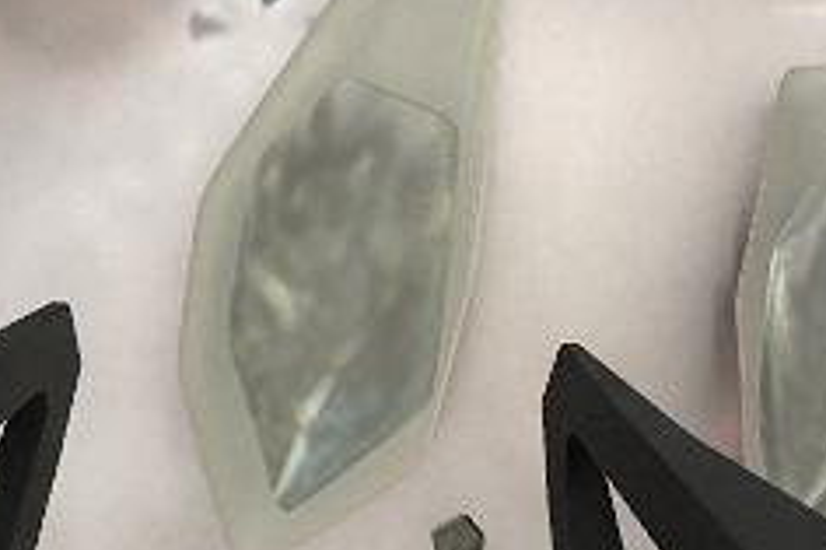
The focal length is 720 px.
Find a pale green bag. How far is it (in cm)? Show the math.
Position in the image: (376, 264)
Edge pixels: (203, 193), (478, 233)
Apparent size = sqrt((478 - 203)^2 + (233 - 193)^2) = 278 px
Real size: about 6.0 cm
Distance from the camera = focal length * real size / apparent size = 720 * 6.0 / 278 = 15.5 cm
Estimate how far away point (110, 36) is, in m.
0.17
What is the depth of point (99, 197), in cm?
17.5
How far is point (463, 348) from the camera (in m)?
0.18
